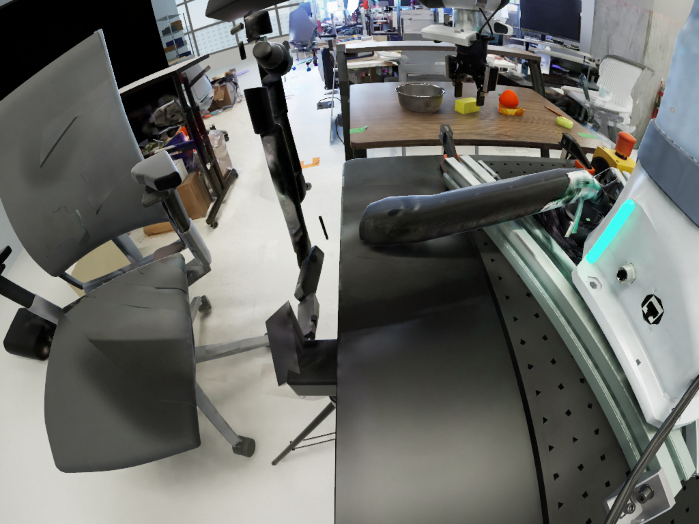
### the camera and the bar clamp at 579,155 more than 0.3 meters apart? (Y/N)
Y

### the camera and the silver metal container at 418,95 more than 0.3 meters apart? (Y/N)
Y

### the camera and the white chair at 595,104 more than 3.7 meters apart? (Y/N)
N

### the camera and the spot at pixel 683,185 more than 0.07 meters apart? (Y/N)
Y

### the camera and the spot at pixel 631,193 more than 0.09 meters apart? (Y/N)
Y

